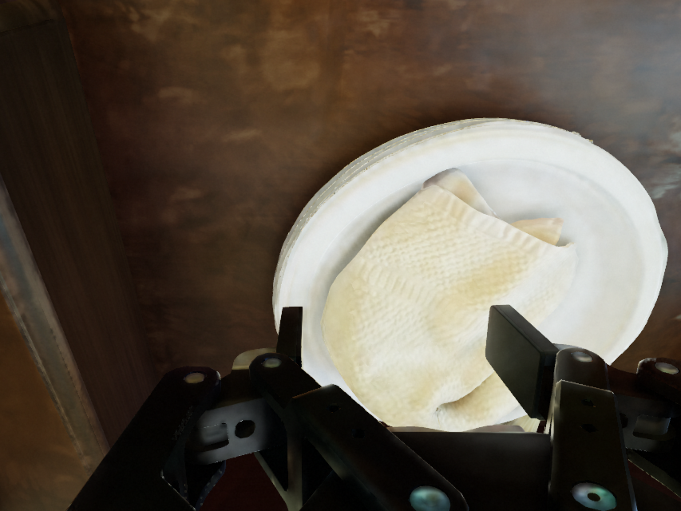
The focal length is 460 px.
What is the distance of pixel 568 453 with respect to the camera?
0.08 metres

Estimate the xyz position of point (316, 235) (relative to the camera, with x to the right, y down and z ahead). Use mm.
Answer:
(-14, -12, 275)

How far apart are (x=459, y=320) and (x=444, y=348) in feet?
0.07

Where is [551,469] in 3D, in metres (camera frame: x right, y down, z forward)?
(0.036, 0.036, 0.080)

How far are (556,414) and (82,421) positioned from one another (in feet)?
0.78

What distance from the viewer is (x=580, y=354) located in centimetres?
12.4

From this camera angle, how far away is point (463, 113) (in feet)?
0.92

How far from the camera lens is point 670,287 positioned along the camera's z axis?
1.214ft

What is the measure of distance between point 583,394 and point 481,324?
0.20 m

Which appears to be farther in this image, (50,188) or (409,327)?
(409,327)

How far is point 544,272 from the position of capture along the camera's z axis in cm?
29.6

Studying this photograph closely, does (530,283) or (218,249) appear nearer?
(530,283)

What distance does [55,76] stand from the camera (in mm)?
229

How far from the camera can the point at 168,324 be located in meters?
0.36

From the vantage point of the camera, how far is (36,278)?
19.5cm

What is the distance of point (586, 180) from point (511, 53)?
83 millimetres

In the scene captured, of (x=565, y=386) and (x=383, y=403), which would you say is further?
(x=383, y=403)
